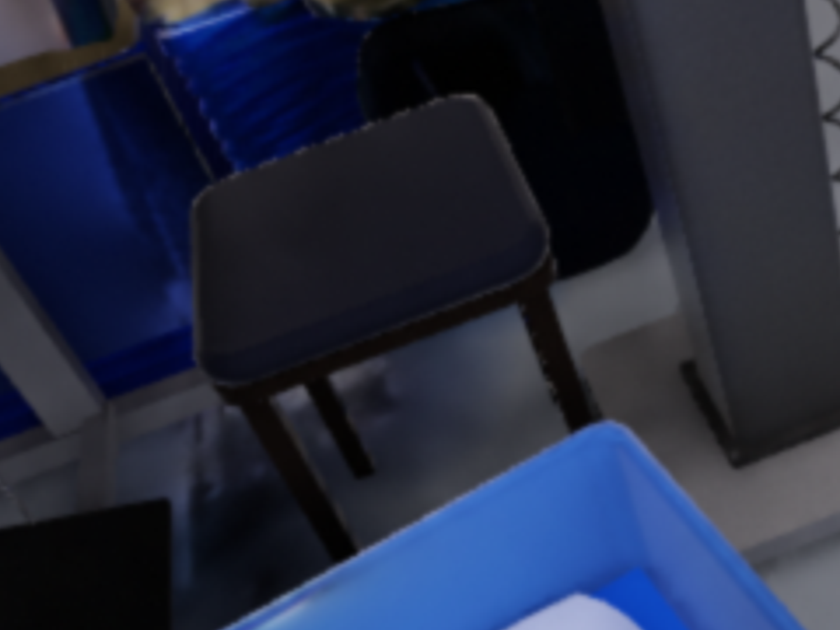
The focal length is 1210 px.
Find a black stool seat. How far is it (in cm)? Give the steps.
Pixel: (435, 201)
Edge pixels: (192, 297), (521, 174)
Apparent size = sqrt((521 - 192)^2 + (297 - 174)^2) = 351 px
True size ≈ 34.3 cm
Distance = focal length * true size / apparent size = 1210 * 34.3 / 351 = 118.2 cm
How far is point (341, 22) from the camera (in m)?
1.586
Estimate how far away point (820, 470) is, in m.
1.359
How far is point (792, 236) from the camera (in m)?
1.235
